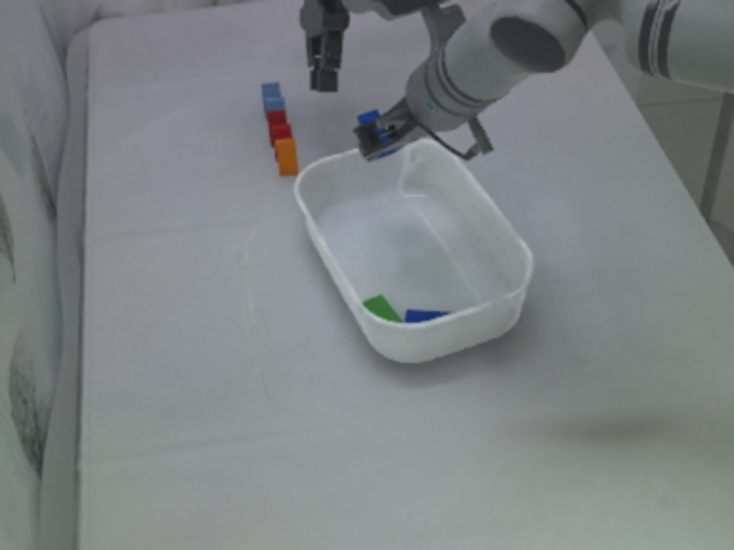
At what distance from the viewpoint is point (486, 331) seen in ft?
3.107

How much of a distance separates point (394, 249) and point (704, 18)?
0.488 meters

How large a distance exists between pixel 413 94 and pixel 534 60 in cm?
17.5

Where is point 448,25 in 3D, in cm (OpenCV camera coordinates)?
(5.9, -18.2, 80.7)

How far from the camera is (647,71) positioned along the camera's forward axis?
64.7cm

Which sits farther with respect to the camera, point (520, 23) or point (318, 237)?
point (318, 237)

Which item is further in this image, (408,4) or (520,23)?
(408,4)

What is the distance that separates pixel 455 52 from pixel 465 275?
12.07 inches

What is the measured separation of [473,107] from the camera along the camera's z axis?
0.801 metres

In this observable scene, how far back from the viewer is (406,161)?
1.095m

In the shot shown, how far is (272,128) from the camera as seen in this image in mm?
1138

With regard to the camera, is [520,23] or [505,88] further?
[505,88]

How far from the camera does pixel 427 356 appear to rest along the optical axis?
940 millimetres

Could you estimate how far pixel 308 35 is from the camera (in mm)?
1067

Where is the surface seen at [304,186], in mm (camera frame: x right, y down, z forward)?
(-59, -84, 1053)

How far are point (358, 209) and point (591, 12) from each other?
0.458 meters

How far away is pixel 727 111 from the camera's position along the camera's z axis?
1900 mm
